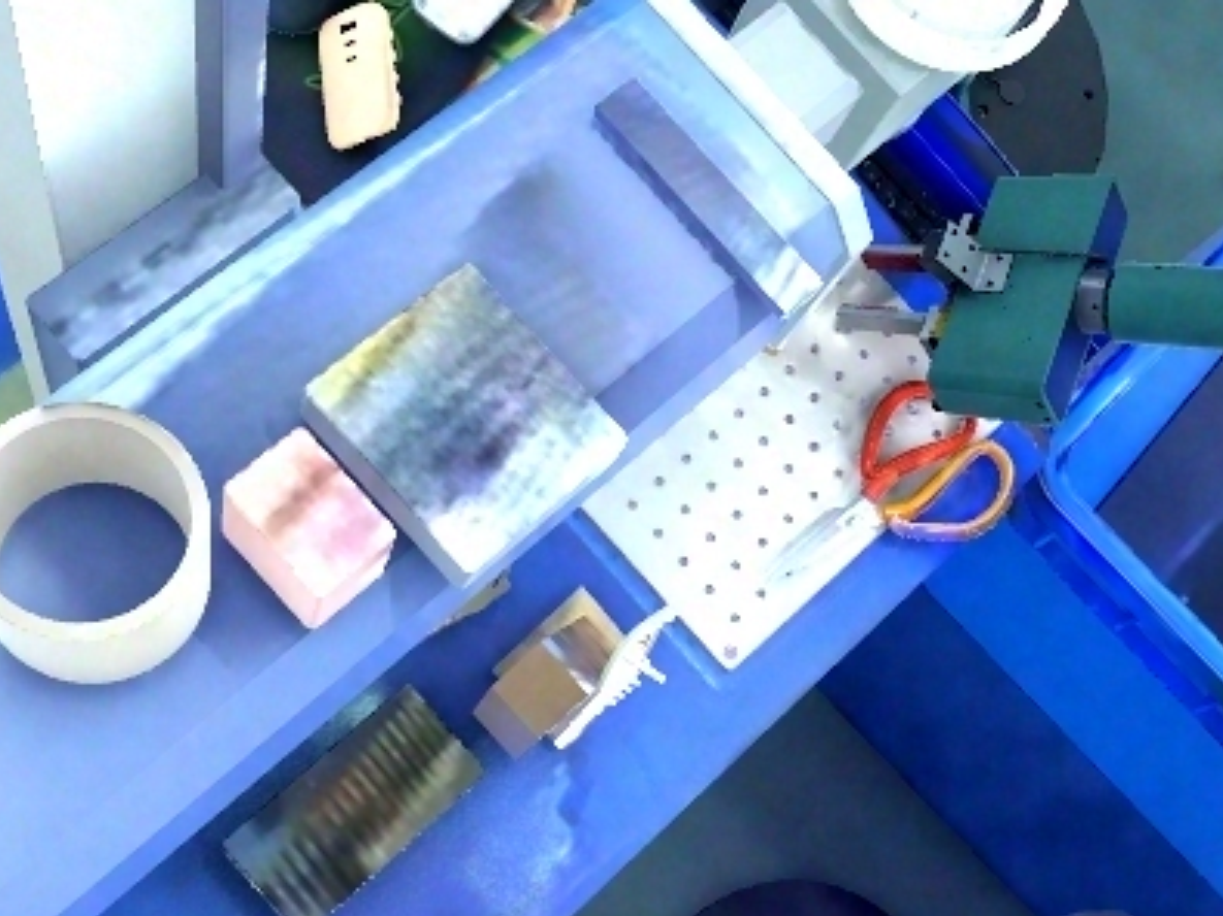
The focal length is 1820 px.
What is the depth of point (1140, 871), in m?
1.64
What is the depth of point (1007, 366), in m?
1.05
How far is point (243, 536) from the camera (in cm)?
67.5
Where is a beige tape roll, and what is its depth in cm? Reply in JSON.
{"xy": [134, 462], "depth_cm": 66.3}
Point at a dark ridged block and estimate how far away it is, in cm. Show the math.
Position in the image: (304, 883)
Edge pixels: (260, 892), (445, 727)
Size in the image = √((445 − 260)² + (892 − 727)²) = 248 px
True size ≈ 13.9 cm
Distance = focal length × true size ÷ size in the image = 1820 × 13.9 ÷ 248 = 102.0 cm
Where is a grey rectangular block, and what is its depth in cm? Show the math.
Position in the image: (469, 450)
Edge pixels: (378, 330), (547, 519)
Size in the image = √((547 − 378)² + (519 − 330)²) = 254 px
True size ≈ 9.8 cm
Distance = focal length × true size ÷ size in the image = 1820 × 9.8 ÷ 254 = 70.2 cm
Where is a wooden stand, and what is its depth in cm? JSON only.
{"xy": [552, 657], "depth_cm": 97.6}
